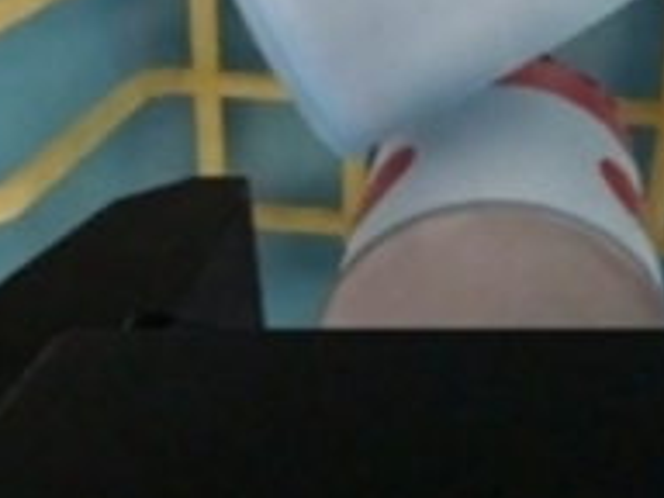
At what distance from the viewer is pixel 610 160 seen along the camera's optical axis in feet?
0.47

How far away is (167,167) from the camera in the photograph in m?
0.20

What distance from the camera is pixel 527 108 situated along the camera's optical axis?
0.15m

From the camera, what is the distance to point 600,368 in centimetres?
3.1

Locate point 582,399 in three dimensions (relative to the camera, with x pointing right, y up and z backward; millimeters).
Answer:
(7, -4, -30)

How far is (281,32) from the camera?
123 millimetres

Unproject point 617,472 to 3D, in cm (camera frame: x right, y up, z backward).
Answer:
(0.7, -0.6, -2.7)

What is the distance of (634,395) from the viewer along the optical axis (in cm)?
3.0

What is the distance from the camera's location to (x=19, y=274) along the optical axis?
94 millimetres

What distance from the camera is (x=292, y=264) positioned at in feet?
0.67

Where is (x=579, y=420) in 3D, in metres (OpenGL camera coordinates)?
(0.007, -0.005, -0.029)

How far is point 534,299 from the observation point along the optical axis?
124 mm
